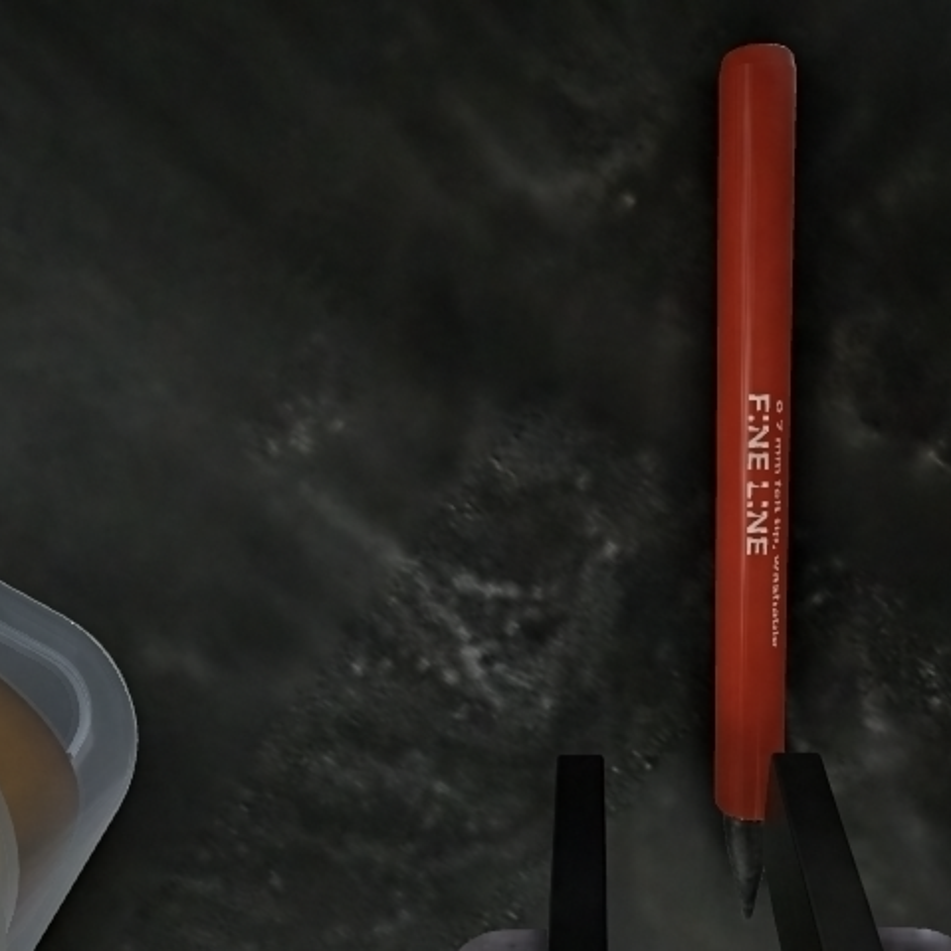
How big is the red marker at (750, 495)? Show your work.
Physical size ≈ 14.6 cm
Edges: (744, 917), (758, 43)
Size in the image = √((758 − 744)² + (917 − 43)²) = 874 px
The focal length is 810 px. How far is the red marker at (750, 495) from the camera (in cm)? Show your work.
Distance = focal length × physical size ÷ size in the image = 810 × 14.6 ÷ 874 = 13.5 cm
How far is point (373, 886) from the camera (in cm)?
15.1
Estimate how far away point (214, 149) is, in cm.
13.3
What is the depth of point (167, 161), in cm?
13.3
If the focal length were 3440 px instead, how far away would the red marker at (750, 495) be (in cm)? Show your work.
Distance = focal length × physical size ÷ size in the image = 3440 × 14.6 ÷ 874 = 57.5 cm
